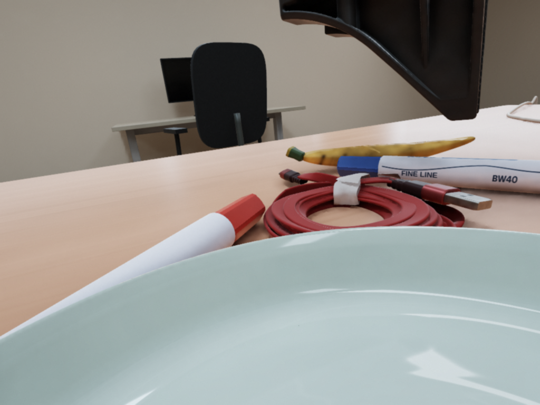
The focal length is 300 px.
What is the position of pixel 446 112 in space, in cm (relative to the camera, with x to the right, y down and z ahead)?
(9.5, -4.9, 16.0)

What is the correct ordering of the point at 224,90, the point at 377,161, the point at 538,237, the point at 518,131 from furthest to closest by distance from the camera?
the point at 224,90 > the point at 518,131 > the point at 377,161 > the point at 538,237

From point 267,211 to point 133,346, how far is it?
9.8cm

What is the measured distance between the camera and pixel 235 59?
5.324 feet

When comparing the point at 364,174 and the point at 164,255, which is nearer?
the point at 164,255

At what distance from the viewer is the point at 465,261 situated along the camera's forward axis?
0.082 metres

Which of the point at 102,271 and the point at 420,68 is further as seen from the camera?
the point at 420,68

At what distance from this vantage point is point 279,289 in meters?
0.087

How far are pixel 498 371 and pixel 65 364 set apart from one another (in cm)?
9.0

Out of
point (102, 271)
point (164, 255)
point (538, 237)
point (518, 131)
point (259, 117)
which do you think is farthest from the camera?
point (259, 117)

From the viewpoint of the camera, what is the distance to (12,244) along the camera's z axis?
169mm

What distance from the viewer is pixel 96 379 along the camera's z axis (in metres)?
0.065

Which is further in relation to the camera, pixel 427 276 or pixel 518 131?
pixel 518 131

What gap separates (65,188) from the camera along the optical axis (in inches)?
11.62

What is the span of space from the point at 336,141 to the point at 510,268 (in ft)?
1.174

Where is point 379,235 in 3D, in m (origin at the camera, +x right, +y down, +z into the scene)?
(0.032, 0.010, 0.087)

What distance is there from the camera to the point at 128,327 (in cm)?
7.1

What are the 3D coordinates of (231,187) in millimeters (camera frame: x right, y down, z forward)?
(-31, -12, 239)

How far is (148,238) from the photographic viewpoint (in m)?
0.160

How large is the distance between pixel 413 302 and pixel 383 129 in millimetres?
457

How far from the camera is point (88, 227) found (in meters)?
0.184

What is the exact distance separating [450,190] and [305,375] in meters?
0.114

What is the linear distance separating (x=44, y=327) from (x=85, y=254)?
0.097 metres
